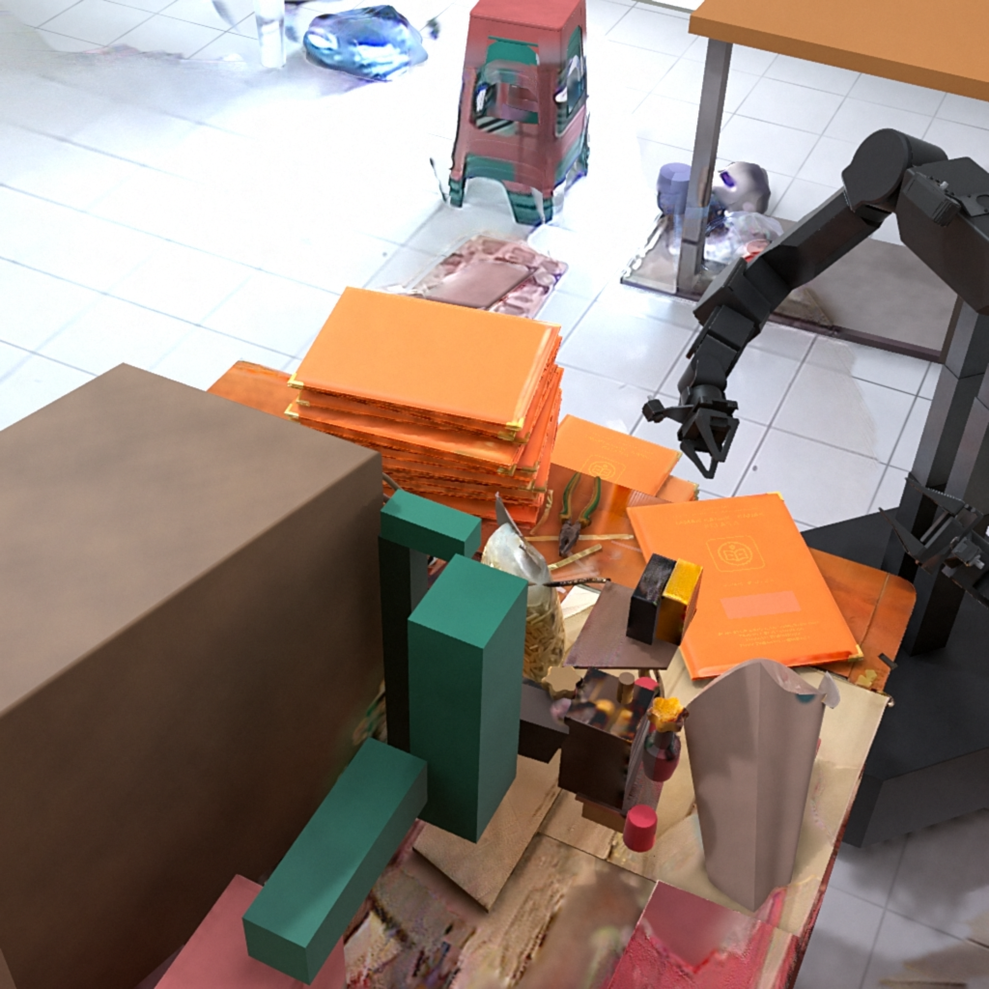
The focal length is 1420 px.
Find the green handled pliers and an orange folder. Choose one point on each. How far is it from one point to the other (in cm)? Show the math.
Green handled pliers: at (572, 537), depth ≈ 209.1 cm
Orange folder: at (414, 357), depth ≈ 207.1 cm
Gap in the image plane ≈ 34.9 cm
Depth gap = 209.1 − 207.1 = 2.0 cm
Distance = √(gap in the image plane² + depth gap²) = √(34.9² + 2.0²) = 35.0 cm
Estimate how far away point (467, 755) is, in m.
1.442
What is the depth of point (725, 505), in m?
2.149
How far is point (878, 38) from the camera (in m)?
3.346
